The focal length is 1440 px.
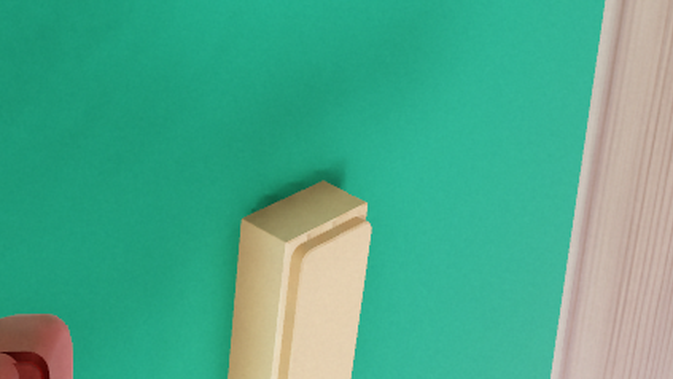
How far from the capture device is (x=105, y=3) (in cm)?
14.5

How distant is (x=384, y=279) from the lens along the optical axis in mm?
212

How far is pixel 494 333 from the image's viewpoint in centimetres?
24.9

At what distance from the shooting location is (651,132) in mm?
293

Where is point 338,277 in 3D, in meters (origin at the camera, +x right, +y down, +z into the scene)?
(0.000, 0.011, 0.183)

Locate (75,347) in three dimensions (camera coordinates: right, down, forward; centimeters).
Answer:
(-3.0, 1.8, 16.3)

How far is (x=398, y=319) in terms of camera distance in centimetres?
22.0

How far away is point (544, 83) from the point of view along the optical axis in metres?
0.227

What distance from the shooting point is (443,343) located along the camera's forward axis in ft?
0.771

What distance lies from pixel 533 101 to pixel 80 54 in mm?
99

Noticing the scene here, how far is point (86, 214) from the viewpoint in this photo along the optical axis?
0.510 ft

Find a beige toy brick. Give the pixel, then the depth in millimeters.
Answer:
(288,295), 179 millimeters

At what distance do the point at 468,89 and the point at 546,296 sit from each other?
63 millimetres
